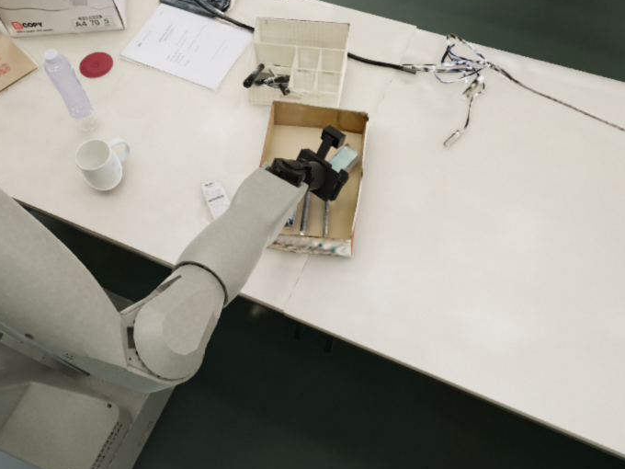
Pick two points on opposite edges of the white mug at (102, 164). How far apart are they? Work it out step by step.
Actual span ≈ 11.2 cm
Endpoints: (101, 139), (103, 190)
Span in the image = sqrt((103 - 101)^2 + (190 - 139)^2) = 51 px
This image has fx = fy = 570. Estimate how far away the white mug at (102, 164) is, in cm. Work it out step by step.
Depth = focal length * actual span / span in the image = 570 * 11.2 / 51 = 125.2 cm
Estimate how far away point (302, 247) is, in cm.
118.6
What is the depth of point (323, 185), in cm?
115.7
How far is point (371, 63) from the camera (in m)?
1.431
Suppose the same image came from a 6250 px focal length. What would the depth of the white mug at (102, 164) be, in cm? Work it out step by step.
Depth = focal length * actual span / span in the image = 6250 * 11.2 / 51 = 1372.5 cm
